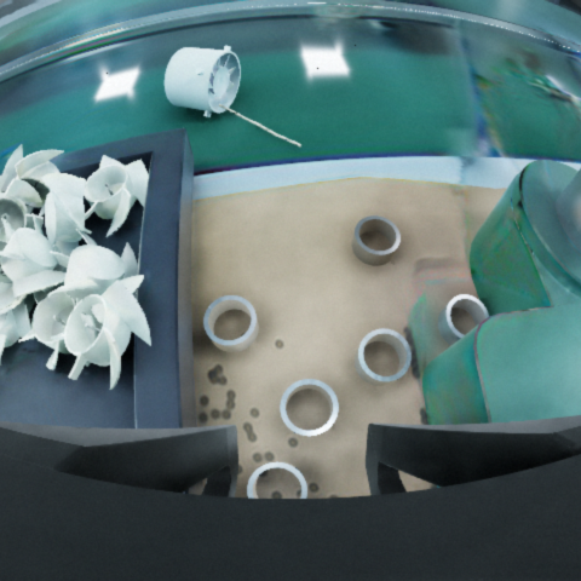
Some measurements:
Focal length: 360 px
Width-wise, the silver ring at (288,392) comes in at 23 millimeters.
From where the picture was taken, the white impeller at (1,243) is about 137 millimeters away.
